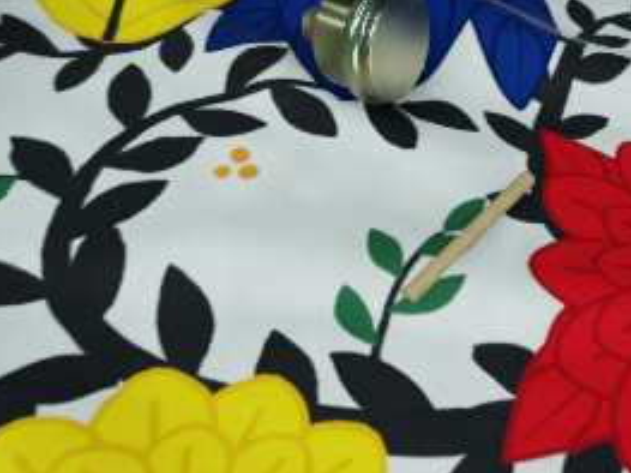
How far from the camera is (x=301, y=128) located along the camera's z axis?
1.033 ft

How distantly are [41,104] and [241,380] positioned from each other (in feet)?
0.587

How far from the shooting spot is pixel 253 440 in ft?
0.718

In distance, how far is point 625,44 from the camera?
337 mm

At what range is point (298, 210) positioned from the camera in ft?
0.917

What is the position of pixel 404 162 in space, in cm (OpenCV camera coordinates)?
(4.5, -3.5, 29.5)

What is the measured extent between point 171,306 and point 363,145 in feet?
0.372

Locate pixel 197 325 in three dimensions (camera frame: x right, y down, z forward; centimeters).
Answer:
(-3.9, 3.4, 25.2)

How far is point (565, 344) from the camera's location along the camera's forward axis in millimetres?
224

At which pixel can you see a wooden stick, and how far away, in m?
(449,258), 0.250 m

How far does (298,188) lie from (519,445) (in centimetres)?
14.9

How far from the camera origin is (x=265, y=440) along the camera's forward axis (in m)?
0.218

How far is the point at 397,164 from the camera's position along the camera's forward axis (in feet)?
0.967

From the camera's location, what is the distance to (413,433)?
0.213m
